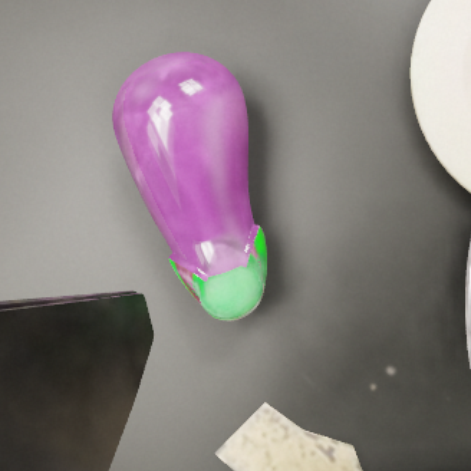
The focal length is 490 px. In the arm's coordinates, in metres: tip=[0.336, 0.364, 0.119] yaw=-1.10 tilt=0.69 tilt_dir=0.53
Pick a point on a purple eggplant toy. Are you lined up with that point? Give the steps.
Purple eggplant toy: at (171, 161)
Going straight down, the gripper lands at: (317, 286)
Offset right in the picture ≈ -0.038 m
Offset up in the picture ≈ 0.035 m
Picture right, in the arm's axes = (cos(yaw), sin(yaw)) = (cos(-1.10), sin(-1.10)) = (0.454, -0.891)
Picture up, in the arm's axes = (-sin(yaw), cos(yaw)) = (0.891, 0.454)
Move = offset right * picture right + offset up * picture up = -0.038 * (0.454, -0.891) + 0.035 * (0.891, 0.454) = (0.014, 0.050) m
New position = tip + move = (0.336, 0.364) + (0.014, 0.050) = (0.350, 0.414) m
Length of the move = sqrt(0.014^2 + 0.050^2) = 0.052 m
Lined up (within 0.02 m)? 0.052 >= 0.02, so no
